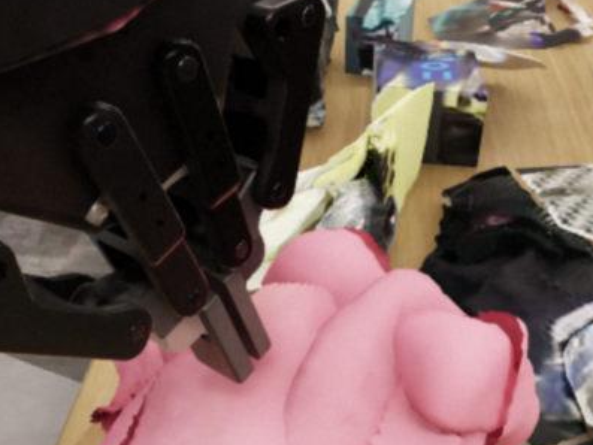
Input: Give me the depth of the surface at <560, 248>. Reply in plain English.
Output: Looking through the camera, the surface at <560, 248> is about 95 cm away.
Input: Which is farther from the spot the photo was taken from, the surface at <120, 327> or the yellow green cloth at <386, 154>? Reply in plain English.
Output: Comparing the yellow green cloth at <386, 154> and the surface at <120, 327>, the more distant object is the yellow green cloth at <386, 154>.
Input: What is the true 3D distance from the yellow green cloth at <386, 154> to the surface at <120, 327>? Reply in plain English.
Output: The distance of the yellow green cloth at <386, 154> from the surface at <120, 327> is about 80 cm.
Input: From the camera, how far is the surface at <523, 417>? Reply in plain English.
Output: The photo places the surface at <523, 417> at a depth of 26 cm.
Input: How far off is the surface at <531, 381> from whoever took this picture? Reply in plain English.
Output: Seen from the camera, the surface at <531, 381> lies at a depth of 25 cm.
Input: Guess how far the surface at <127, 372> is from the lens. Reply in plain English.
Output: In camera coordinates, the surface at <127, 372> has a depth of 39 cm.
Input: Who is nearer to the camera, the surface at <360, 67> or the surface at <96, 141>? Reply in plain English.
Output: Looking at the surface at <360, 67> and the surface at <96, 141>, what sits nearer the lens is the surface at <96, 141>.
